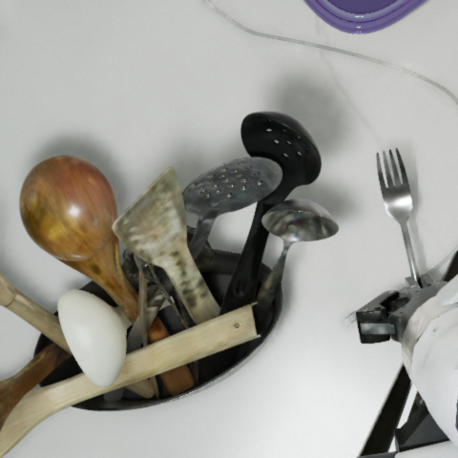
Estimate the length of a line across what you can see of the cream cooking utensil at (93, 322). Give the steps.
Actual size ≈ 7.5 cm
Edge pixels: (77, 290), (119, 373)
Apparent size = √((119 − 77)² + (373 − 290)²) = 93 px
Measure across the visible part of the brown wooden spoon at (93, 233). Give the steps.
Actual size ≈ 6.4 cm
Edge pixels: (67, 265), (117, 204)
Apparent size = √((117 − 67)² + (265 − 204)²) = 79 px
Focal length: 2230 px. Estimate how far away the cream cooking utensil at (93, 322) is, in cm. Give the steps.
Depth = focal length × actual size ÷ apparent size = 2230 × 7.5 ÷ 93 = 179.8 cm
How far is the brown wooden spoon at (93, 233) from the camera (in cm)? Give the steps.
Depth = focal length × actual size ÷ apparent size = 2230 × 6.4 ÷ 79 = 180.7 cm
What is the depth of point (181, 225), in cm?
170.9
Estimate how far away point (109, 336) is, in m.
1.771
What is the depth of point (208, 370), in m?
1.918
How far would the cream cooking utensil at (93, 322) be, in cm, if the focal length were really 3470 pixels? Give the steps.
Depth = focal length × actual size ÷ apparent size = 3470 × 7.5 ÷ 93 = 279.8 cm
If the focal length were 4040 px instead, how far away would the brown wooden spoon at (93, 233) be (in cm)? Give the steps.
Depth = focal length × actual size ÷ apparent size = 4040 × 6.4 ÷ 79 = 327.3 cm
